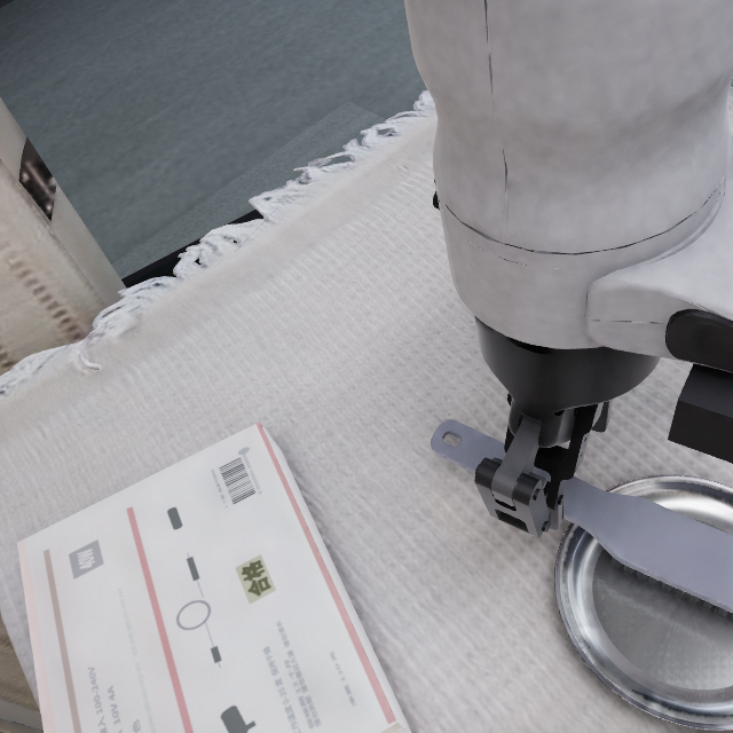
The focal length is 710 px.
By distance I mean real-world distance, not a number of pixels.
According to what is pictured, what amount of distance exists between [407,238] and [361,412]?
176mm

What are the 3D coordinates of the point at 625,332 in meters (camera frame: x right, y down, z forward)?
(0.080, -0.010, 0.218)

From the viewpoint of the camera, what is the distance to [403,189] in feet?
2.11

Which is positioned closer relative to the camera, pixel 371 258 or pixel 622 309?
pixel 622 309

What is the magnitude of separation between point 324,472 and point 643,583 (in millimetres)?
209

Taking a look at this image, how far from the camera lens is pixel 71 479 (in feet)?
1.71

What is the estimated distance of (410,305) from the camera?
22.04 inches

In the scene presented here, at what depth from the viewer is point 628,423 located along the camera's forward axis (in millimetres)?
462

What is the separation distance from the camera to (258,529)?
419mm

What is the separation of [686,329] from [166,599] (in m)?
0.32

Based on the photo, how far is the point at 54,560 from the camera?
433 mm

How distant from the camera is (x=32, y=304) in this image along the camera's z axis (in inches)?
25.81

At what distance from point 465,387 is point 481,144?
0.33 metres

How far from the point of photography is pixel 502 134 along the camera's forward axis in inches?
6.93

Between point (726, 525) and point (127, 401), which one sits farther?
point (127, 401)

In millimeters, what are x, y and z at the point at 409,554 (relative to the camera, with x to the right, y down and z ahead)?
(26, 116, 438)

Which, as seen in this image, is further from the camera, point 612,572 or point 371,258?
point 371,258

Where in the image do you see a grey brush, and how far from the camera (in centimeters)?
(641,543), 38.2 centimeters
